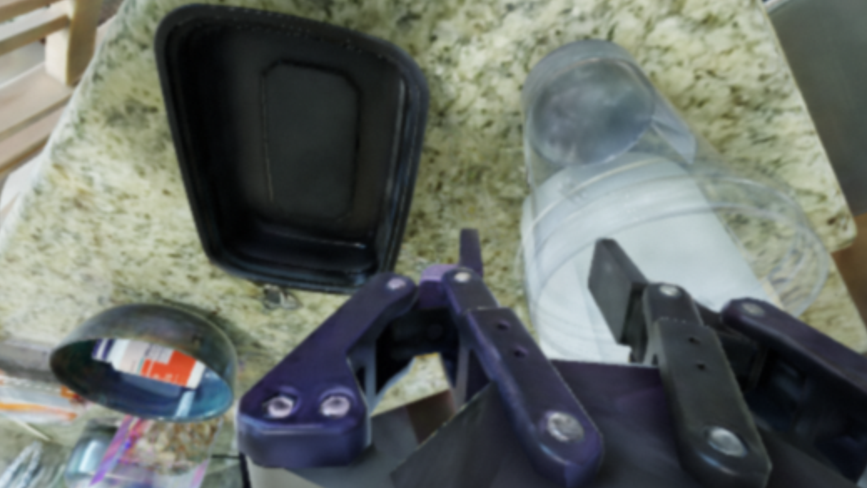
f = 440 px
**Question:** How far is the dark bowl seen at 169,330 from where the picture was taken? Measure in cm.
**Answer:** About 42.4 centimetres

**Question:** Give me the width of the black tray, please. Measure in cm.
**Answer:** About 15.2 centimetres

